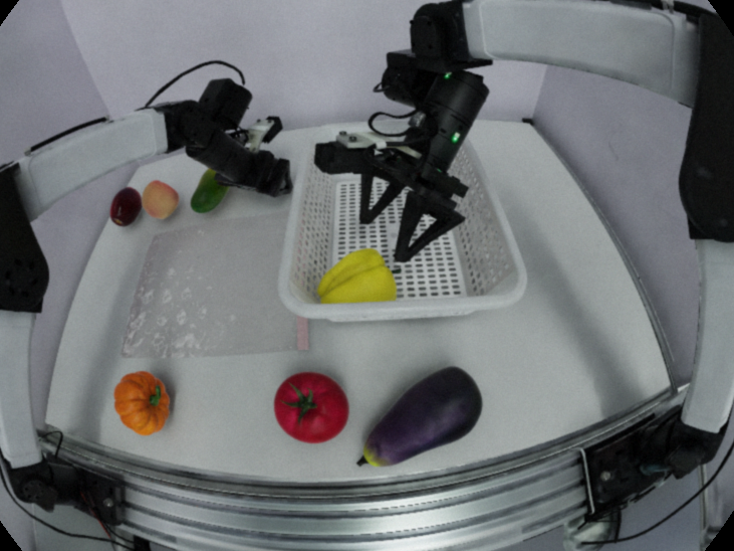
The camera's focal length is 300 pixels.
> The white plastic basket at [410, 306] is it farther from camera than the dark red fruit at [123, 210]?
No.
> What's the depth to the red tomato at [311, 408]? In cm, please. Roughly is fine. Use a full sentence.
The red tomato at [311, 408] is at a depth of 28cm.
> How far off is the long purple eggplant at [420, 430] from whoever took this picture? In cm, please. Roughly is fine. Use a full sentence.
Along the camera's viewing axis, the long purple eggplant at [420, 430] is 25cm out.
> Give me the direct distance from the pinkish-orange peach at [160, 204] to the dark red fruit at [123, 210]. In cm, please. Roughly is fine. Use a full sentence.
A string stretched from the pinkish-orange peach at [160, 204] to the dark red fruit at [123, 210] would measure 11cm.
